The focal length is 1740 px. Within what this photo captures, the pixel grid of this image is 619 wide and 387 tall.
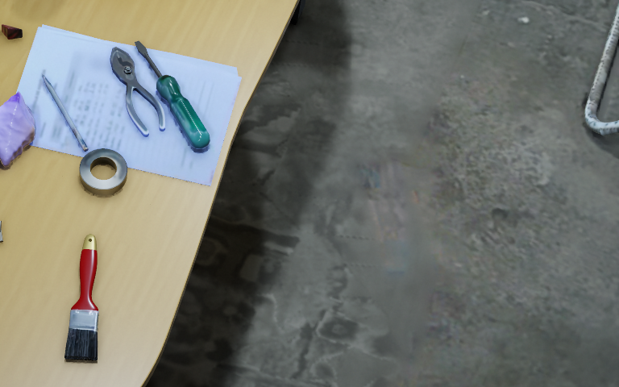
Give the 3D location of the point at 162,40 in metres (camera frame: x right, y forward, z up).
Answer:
(-0.222, 2.627, 0.230)

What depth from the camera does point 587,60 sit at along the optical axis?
366.7 cm

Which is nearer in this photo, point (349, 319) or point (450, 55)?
point (349, 319)

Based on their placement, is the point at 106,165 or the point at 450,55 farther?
the point at 450,55

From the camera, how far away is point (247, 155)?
3439 millimetres

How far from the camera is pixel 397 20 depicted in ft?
12.020

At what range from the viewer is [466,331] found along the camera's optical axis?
328.5cm

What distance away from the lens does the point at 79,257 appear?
241.2 centimetres

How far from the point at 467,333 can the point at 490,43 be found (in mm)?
697

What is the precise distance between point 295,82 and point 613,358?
0.848 meters

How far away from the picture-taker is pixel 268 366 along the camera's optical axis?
319.8 centimetres

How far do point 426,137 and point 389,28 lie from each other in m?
0.278

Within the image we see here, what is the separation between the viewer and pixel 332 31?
11.904 ft

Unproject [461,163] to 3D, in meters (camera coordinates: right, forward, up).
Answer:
(0.304, 3.489, 0.061)

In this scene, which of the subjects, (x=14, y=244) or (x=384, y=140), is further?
(x=384, y=140)

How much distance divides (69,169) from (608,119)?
1.467 m

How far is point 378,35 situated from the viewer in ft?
11.932

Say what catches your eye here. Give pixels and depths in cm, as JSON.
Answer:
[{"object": "ballpoint pen", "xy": [59, 104], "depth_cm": 253.2}, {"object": "pliers", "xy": [117, 59], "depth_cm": 258.6}, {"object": "green handled screwdriver", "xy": [179, 112], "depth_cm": 252.8}, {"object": "paint brush", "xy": [80, 311], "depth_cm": 235.5}]
